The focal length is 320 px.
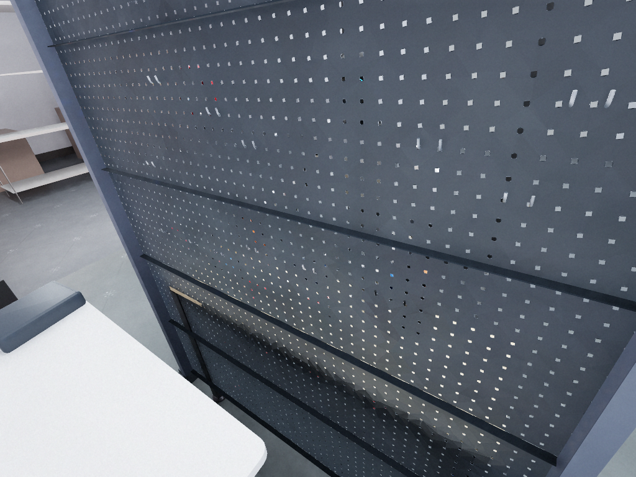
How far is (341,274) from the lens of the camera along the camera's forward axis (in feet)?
1.83

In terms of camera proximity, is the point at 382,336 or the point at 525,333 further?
the point at 382,336

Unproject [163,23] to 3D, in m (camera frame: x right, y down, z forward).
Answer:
(-0.243, -0.338, 0.501)

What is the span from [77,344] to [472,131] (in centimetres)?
90.6

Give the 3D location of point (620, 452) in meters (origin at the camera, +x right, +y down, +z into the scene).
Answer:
(1.041, 0.737, 1.093)

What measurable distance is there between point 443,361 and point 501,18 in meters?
0.46

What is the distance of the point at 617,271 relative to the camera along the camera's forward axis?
0.32 metres

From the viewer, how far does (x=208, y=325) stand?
40.62 inches

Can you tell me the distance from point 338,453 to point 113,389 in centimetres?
63.3

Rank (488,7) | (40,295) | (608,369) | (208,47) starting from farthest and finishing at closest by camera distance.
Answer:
(40,295) → (208,47) → (608,369) → (488,7)

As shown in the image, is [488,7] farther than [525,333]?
No

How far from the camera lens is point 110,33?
0.61 meters

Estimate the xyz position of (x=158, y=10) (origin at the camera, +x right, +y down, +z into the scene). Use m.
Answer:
(-0.259, -0.370, 0.515)

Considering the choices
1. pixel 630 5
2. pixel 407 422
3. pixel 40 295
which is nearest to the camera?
pixel 630 5

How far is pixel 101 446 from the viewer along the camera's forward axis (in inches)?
21.20

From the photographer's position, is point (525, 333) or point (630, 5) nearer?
point (630, 5)

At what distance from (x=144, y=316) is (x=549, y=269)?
2.03 meters

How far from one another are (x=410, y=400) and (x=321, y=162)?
1.572ft

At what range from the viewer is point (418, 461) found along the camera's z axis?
27.30 inches

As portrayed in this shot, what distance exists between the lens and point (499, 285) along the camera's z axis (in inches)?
15.75

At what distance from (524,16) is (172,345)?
4.523 ft

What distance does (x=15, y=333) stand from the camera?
2.411ft

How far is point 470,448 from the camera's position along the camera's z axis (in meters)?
0.58
